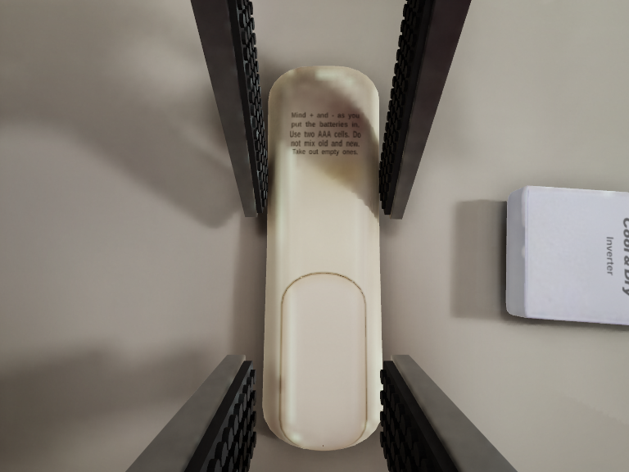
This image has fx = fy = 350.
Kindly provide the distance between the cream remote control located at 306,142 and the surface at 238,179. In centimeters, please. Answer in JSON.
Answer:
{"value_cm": 3.1}
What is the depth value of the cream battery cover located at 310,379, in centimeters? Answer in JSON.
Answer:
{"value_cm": 12.0}
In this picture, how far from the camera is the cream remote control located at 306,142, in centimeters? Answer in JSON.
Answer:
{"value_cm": 13.2}
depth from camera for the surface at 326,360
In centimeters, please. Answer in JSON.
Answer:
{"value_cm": 12.0}
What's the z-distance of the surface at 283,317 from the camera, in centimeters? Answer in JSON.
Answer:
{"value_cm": 12.3}
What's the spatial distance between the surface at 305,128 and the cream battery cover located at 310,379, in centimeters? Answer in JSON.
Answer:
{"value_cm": 9.1}
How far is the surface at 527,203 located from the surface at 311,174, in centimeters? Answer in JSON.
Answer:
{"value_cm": 8.0}
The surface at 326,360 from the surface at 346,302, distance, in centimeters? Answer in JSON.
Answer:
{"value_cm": 2.1}
